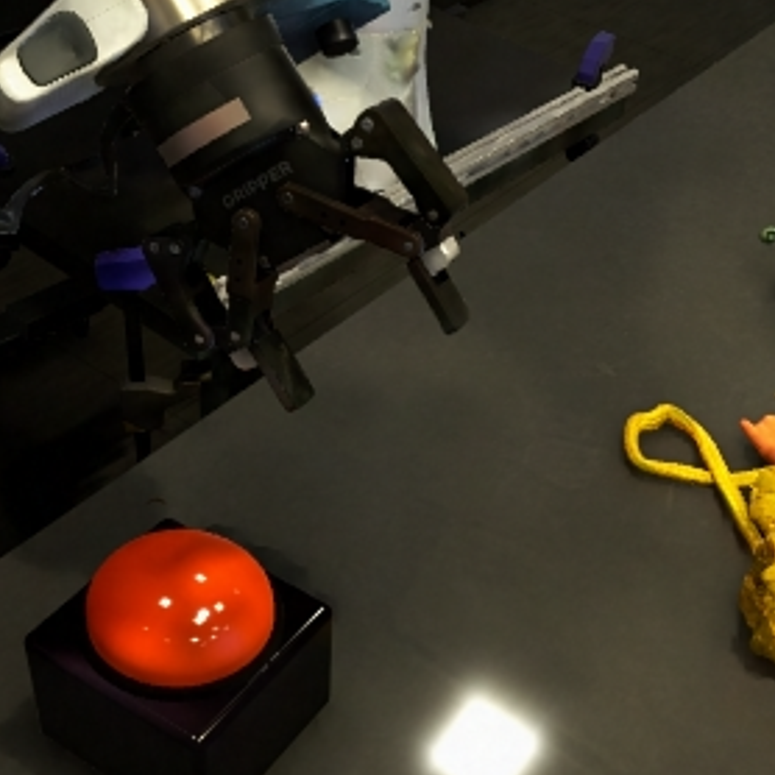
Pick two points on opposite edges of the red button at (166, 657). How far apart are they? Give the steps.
Actual size: about 12.7 cm
Opposite edges: (72, 595), (292, 741)
Size in the image = sqrt((292 - 72)^2 + (741 - 595)^2) = 264 px
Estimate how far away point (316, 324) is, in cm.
245.2
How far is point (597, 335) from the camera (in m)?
0.978
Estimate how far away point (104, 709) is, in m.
0.612
